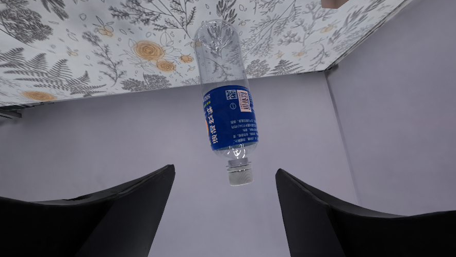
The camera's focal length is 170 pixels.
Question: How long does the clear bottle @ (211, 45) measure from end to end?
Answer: Best guess, 18.2 cm.

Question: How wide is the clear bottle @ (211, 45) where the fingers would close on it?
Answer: I'd estimate 5.7 cm.

